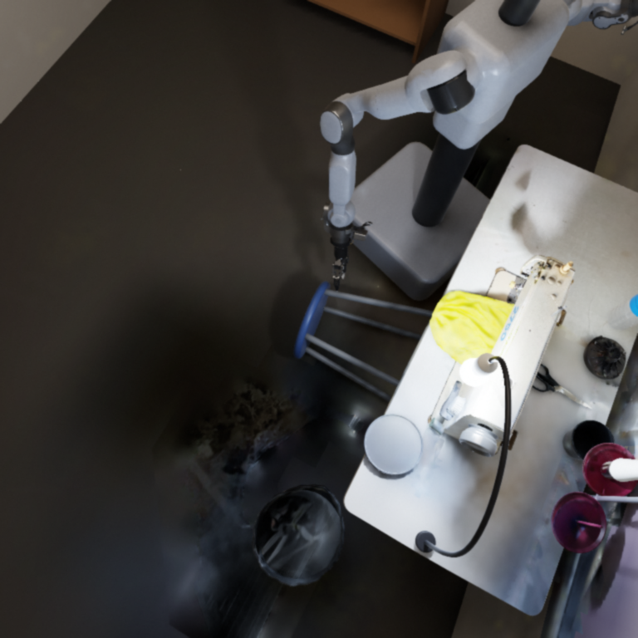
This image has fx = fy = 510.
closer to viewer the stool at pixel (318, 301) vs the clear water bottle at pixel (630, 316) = the clear water bottle
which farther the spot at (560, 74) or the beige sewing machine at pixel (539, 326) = the spot at (560, 74)
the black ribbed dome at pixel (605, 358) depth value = 1.32 metres
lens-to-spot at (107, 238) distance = 2.31 metres
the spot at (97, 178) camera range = 2.40 metres
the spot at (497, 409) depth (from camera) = 1.10 metres
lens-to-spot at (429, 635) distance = 1.84 metres
